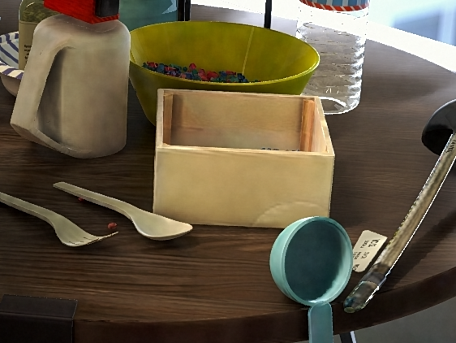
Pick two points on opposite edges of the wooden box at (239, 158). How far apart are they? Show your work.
Actual size ≈ 13.3 cm
Opposite edges: (155, 155), (334, 163)
Size in pixels = √((334 - 155)² + (163 - 155)²) = 179 px
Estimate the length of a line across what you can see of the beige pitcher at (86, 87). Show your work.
Actual size ≈ 9.0 cm
Opposite edges: (21, 80), (128, 92)
Size in pixels = √((128 - 21)² + (92 - 80)²) = 108 px
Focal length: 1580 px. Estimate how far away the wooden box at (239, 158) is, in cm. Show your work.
Distance from the camera = focal length × actual size / size in pixels = 1580 × 13.3 / 179 = 117.4 cm
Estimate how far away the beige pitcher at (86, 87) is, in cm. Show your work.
Distance from the camera = focal length × actual size / size in pixels = 1580 × 9.0 / 108 = 131.7 cm
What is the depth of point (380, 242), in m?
1.162
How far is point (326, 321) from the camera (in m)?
1.069
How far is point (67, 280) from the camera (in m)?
1.082
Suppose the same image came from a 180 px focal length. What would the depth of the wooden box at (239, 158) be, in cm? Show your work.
Distance from the camera = focal length × actual size / size in pixels = 180 × 13.3 / 179 = 13.4 cm
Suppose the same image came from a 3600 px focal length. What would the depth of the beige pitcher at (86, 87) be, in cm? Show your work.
Distance from the camera = focal length × actual size / size in pixels = 3600 × 9.0 / 108 = 300.0 cm
